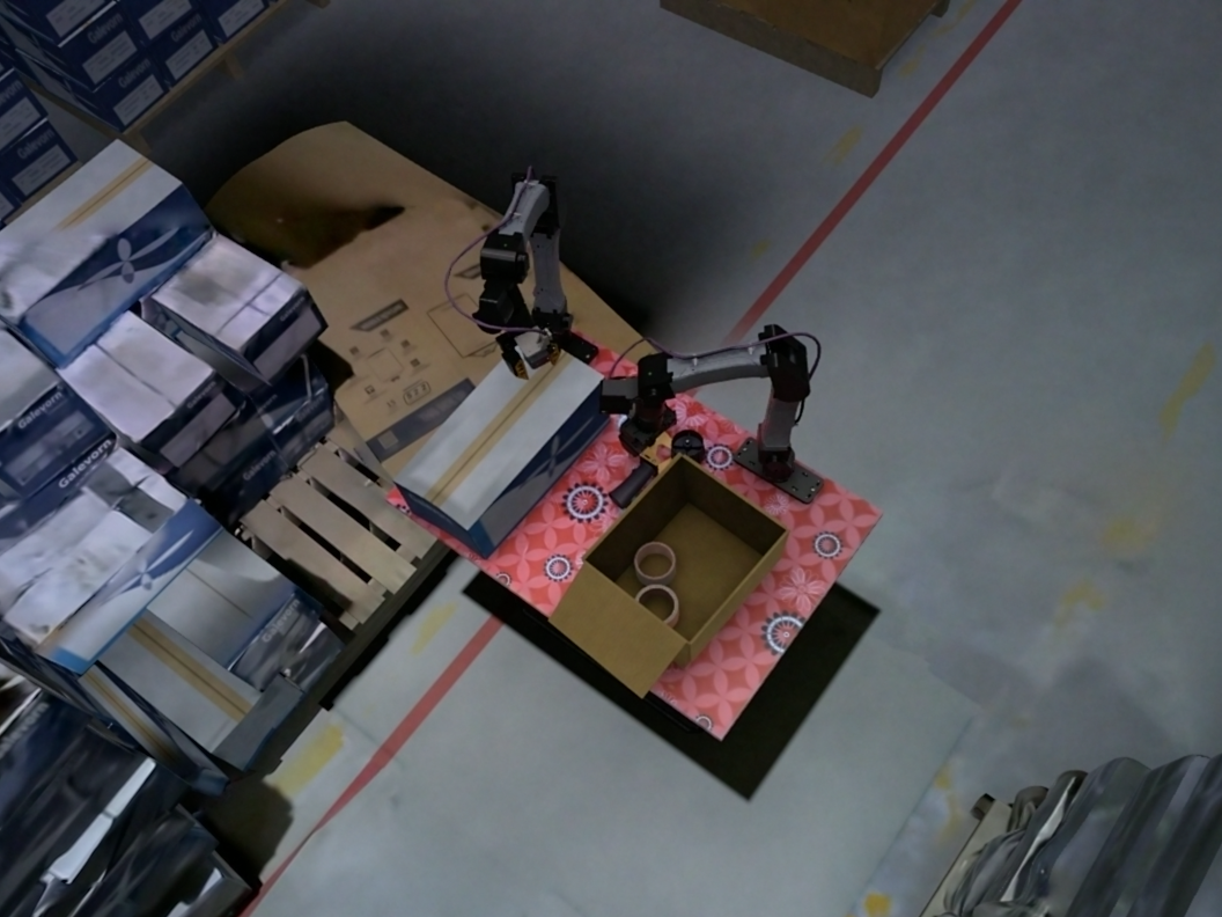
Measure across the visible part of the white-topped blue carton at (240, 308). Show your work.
Real span ≈ 29.4 cm
Edge pixels: (215, 351), (269, 262)
Span in the image = √((269 - 215)² + (351 - 262)²) = 104 px
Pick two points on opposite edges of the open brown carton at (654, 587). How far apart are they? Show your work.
Real span ≈ 43.4 cm
Edge pixels: (594, 658), (738, 491)
Span in the image = √((738 - 594)² + (658 - 491)²) = 221 px
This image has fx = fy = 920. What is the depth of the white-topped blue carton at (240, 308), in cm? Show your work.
Distance from the camera = focal length · real span / span in the image = 920 · 29.4 / 104 = 260.1 cm
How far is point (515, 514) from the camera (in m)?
1.989
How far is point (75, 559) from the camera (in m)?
2.156
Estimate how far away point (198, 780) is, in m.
2.348
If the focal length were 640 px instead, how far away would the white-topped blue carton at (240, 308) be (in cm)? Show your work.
Distance from the camera = focal length · real span / span in the image = 640 · 29.4 / 104 = 180.9 cm
